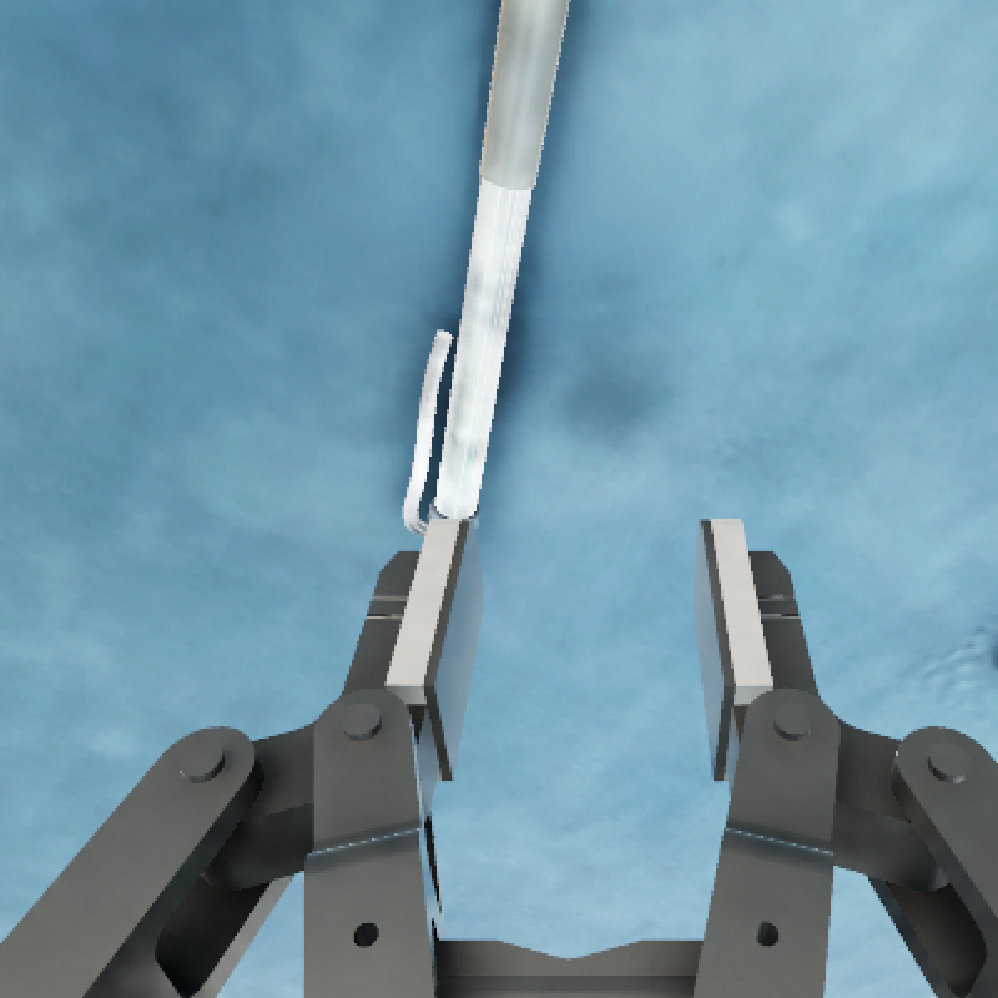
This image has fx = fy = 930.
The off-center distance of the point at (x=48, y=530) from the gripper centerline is 12 cm left.
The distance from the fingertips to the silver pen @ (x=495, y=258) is 6 cm.
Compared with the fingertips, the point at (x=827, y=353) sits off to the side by 5 cm right.
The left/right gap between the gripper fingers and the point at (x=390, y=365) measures 4 cm left.
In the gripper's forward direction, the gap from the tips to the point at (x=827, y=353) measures 4 cm.
